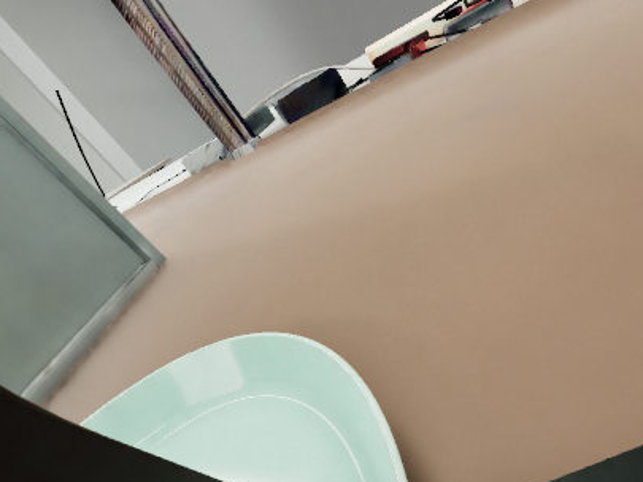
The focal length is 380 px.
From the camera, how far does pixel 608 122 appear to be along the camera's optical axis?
0.526ft

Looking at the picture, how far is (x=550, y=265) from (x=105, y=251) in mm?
369

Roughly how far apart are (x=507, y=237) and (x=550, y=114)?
110 millimetres

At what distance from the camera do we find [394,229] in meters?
0.200

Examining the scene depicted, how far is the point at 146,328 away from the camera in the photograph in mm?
292

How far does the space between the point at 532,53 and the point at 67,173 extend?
1.369 feet

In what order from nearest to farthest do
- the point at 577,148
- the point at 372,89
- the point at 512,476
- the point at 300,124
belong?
the point at 512,476, the point at 577,148, the point at 372,89, the point at 300,124

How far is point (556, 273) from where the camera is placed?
0.367 ft

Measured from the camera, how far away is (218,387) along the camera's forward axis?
0.161 m

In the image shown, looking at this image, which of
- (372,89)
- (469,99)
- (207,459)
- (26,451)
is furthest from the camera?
(372,89)

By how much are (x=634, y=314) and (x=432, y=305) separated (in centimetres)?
6.4

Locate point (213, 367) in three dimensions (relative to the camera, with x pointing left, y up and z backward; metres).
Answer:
(0.040, -0.050, -0.161)

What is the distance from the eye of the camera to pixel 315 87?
69.2 centimetres

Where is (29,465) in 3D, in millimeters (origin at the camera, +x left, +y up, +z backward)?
(13, -10, -20)

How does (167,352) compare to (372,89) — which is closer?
(167,352)

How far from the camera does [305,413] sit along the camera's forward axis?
4.96 inches

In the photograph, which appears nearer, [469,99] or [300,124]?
[469,99]

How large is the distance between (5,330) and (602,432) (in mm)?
340

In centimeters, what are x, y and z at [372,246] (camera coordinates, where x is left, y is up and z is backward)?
(-2.9, -0.3, -19.9)

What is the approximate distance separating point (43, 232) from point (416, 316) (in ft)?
1.051

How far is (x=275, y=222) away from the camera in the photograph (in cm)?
32.6

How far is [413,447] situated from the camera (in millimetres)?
97
